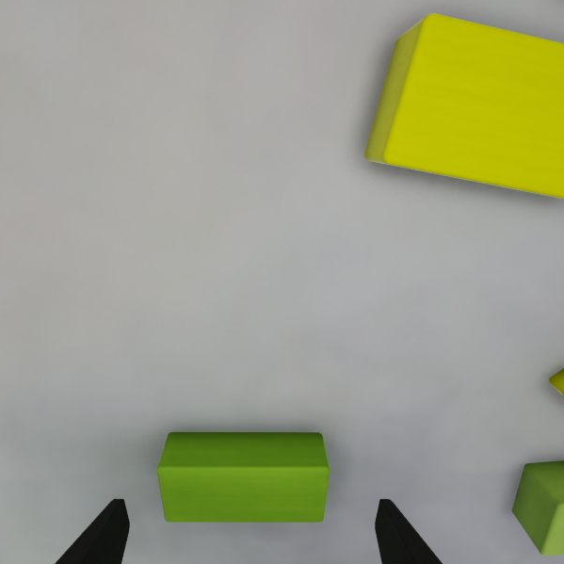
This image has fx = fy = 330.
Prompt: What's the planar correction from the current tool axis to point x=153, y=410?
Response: Left 34 millimeters, up 22 millimeters.

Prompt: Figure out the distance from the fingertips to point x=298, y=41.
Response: 130 millimeters.

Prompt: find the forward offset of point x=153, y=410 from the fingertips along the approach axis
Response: 19 millimeters.

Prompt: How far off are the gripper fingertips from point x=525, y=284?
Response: 107 millimeters.

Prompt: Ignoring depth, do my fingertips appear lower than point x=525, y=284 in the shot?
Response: Yes.

